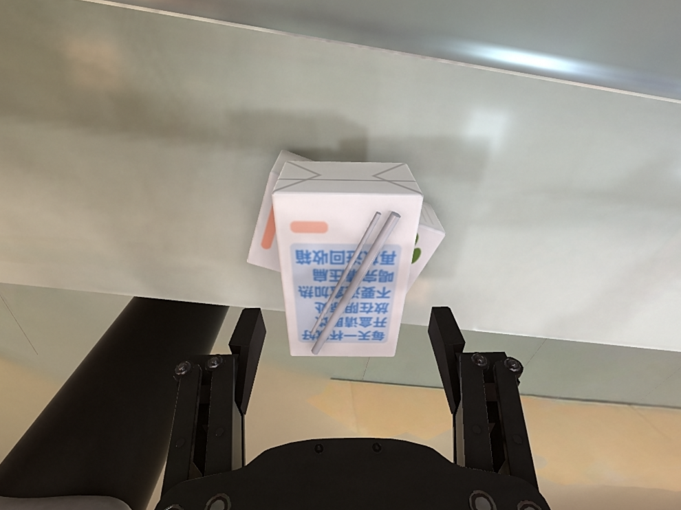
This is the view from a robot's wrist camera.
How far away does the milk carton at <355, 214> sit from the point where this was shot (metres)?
0.131 m.

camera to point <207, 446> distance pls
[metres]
0.085 m.

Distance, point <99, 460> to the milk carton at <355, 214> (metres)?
0.317 m.

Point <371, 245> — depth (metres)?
0.140 m.

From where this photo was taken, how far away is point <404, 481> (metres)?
0.075 m.

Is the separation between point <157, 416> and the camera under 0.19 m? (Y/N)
N.

